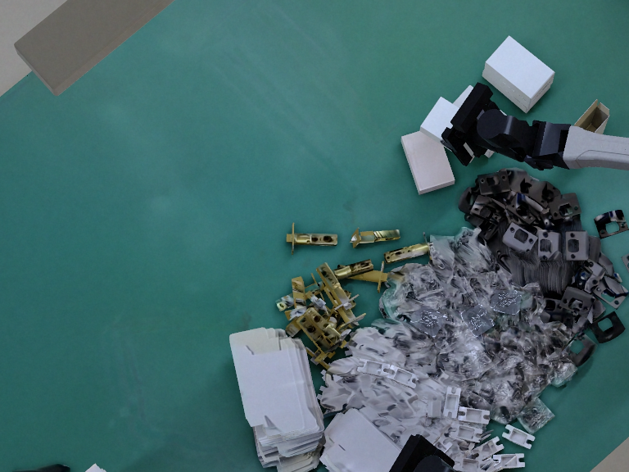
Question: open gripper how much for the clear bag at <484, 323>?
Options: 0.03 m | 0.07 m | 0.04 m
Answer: 0.04 m

